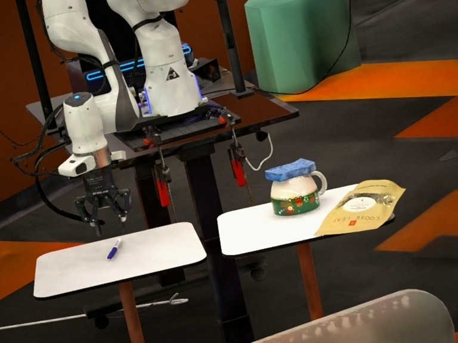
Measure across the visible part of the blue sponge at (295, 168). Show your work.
True size: about 12.6 cm
Endpoints: (266, 178), (314, 162)
Size in the image = sqrt((314 - 266)^2 + (178 - 162)^2) = 51 px
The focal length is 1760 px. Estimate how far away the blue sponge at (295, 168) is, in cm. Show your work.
Depth = focal length * true size / size in the image = 1760 * 12.6 / 51 = 434.8 cm
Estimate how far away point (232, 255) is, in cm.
415.0
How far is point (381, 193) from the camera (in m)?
4.226
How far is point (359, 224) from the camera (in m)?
4.144
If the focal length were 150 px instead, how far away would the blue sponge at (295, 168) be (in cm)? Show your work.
Depth = focal length * true size / size in the image = 150 * 12.6 / 51 = 37.1 cm
